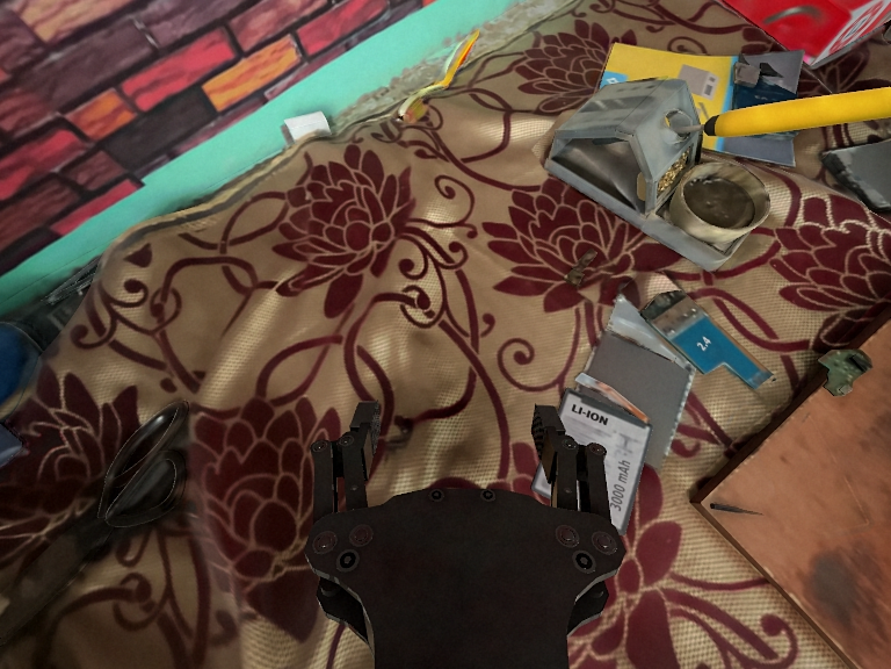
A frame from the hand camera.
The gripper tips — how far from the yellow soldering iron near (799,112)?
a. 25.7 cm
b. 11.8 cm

a

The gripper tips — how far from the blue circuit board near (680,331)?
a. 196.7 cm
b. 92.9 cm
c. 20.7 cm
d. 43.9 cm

c

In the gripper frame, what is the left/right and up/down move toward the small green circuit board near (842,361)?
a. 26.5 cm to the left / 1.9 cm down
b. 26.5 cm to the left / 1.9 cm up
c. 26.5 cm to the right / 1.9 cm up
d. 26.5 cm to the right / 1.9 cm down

d

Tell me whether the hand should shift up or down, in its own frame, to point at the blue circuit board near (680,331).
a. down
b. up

a

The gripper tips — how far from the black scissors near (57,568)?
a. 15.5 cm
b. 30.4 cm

b

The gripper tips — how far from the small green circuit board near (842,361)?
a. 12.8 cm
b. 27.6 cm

b

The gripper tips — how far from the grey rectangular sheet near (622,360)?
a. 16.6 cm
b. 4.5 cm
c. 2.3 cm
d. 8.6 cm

a

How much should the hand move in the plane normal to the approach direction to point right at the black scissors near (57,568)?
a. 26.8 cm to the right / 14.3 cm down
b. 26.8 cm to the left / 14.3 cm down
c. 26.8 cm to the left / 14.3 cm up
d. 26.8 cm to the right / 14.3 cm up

b

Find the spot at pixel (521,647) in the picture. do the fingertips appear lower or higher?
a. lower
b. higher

b

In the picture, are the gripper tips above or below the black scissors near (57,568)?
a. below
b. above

b

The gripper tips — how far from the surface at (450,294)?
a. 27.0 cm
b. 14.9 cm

b

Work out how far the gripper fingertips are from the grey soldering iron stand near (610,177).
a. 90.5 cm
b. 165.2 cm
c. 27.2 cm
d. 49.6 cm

c

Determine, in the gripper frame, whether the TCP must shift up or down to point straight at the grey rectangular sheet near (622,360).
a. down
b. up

a

